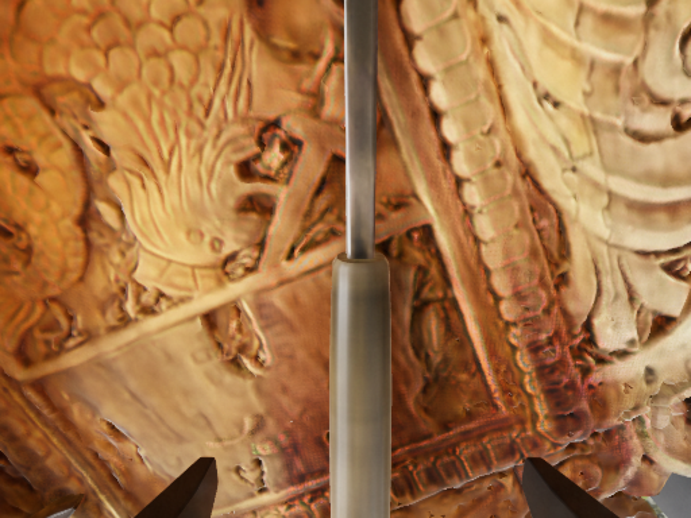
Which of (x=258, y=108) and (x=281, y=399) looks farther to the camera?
(x=281, y=399)

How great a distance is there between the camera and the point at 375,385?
12.9 centimetres

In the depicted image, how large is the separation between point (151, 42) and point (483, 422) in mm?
166

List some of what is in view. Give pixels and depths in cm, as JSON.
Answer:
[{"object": "olive-brown handled chisel", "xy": [354, 277], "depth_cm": 12.0}]

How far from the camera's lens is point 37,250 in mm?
135

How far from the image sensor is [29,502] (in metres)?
0.17

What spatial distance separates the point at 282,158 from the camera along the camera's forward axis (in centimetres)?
12.5

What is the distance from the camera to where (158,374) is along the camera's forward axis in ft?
0.48

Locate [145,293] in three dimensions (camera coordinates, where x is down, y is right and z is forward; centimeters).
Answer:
(1.2, -6.8, 14.1)

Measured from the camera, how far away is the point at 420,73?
11.9cm

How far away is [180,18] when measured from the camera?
113 millimetres

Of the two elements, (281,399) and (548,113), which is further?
(281,399)

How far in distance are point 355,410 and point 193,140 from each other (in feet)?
0.31

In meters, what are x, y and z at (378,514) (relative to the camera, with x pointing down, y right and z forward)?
(0.088, 0.011, 0.143)

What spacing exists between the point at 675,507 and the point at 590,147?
0.43m

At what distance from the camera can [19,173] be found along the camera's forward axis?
12.6cm

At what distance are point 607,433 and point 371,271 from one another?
0.409ft
